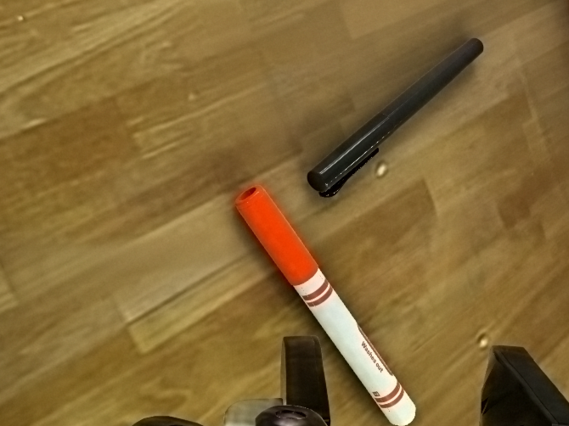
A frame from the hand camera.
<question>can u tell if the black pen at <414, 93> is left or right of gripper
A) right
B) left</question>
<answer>A</answer>
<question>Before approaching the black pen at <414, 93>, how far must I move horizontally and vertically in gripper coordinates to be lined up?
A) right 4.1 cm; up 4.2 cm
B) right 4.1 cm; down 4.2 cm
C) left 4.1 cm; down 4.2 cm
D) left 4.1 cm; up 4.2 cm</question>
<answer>A</answer>
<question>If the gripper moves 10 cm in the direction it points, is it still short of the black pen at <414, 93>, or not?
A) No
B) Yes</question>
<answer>B</answer>
